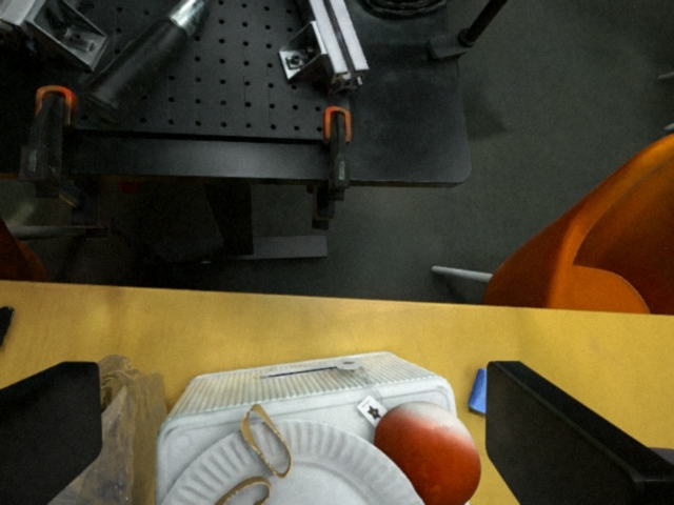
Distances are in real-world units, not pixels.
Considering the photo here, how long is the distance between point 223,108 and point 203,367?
0.31m

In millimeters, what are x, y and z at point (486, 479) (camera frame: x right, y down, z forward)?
(213, 325, 486)

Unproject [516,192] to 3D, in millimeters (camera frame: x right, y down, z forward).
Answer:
(798, -269, 1511)

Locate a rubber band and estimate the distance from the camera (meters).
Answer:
(261,411), 0.258 meters

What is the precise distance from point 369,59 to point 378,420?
409 mm

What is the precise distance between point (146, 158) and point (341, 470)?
1.098 feet

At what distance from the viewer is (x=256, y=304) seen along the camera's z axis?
1.520 ft

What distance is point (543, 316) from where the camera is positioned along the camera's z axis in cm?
56.2

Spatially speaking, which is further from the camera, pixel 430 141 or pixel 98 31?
pixel 430 141

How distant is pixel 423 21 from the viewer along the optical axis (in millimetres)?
456

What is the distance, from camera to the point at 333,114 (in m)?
0.38

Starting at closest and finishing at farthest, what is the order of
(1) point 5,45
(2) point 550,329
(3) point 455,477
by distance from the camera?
(3) point 455,477, (1) point 5,45, (2) point 550,329

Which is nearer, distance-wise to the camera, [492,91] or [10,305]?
[10,305]

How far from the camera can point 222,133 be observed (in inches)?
13.68

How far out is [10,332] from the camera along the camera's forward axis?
395mm

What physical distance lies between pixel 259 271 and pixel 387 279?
473mm

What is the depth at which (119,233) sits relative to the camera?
0.45 metres

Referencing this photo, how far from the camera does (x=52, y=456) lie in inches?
2.47
